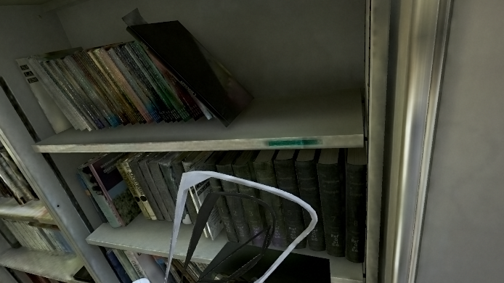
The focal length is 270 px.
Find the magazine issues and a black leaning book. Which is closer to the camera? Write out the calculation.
Magazine issues: pixel (91, 74), depth ≈ 76.2 cm
Black leaning book: pixel (155, 37), depth ≈ 62.3 cm
Comparison: 62.3 < 76.2
Closer: black leaning book
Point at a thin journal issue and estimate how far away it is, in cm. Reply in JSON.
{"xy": [150, 108], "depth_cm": 75.6}
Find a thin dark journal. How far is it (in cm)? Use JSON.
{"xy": [162, 109], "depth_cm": 74.3}
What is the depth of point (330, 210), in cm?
63.7
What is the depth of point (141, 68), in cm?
69.9
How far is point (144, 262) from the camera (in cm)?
111.5
